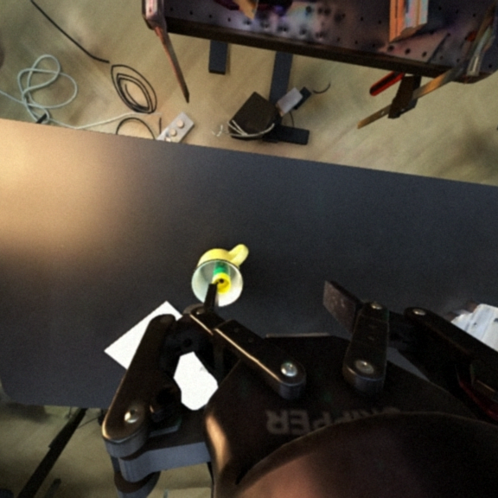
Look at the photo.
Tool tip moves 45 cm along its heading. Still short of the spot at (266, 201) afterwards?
No.
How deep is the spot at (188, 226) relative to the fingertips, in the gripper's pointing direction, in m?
0.248 m.
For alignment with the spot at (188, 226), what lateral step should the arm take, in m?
0.117 m left.
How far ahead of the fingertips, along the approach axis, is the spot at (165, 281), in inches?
9.9 in.
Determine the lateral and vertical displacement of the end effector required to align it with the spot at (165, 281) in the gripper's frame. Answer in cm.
17.5 cm left, then 10.6 cm down.
